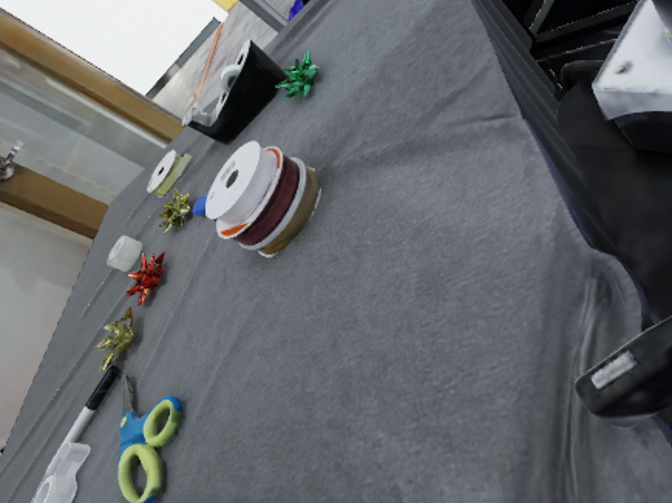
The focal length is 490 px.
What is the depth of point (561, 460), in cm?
20.8
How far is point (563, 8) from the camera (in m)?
1.481
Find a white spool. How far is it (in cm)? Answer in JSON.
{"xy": [251, 168], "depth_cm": 43.4}
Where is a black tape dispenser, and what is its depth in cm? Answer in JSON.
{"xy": [249, 99], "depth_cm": 67.4}
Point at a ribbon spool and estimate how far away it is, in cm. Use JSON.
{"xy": [173, 168], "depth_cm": 81.1}
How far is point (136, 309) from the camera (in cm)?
65.2
